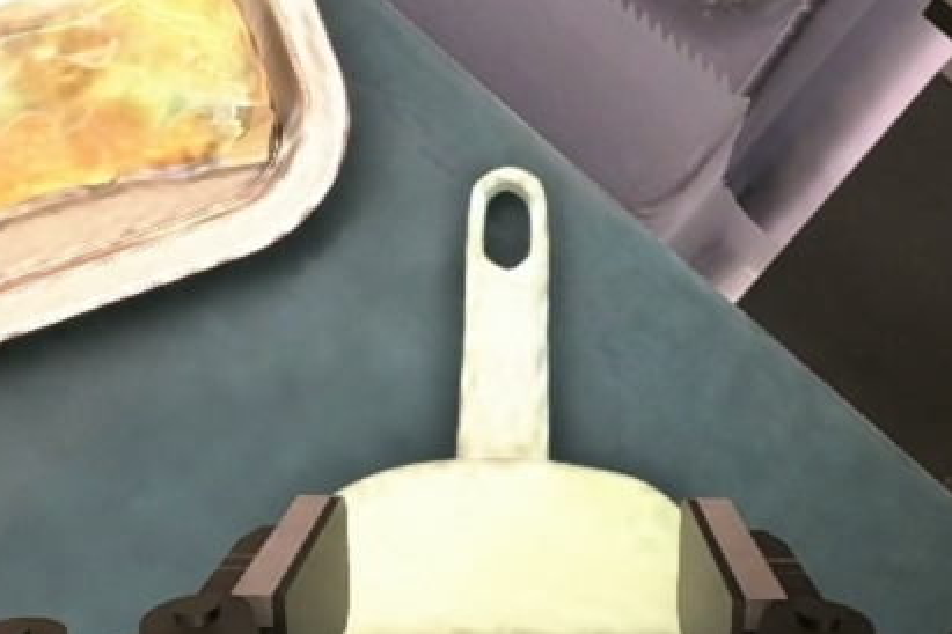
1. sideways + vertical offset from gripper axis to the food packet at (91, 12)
4.2 inches left; 3.7 inches up
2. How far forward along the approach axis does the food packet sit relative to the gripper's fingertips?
4.5 inches
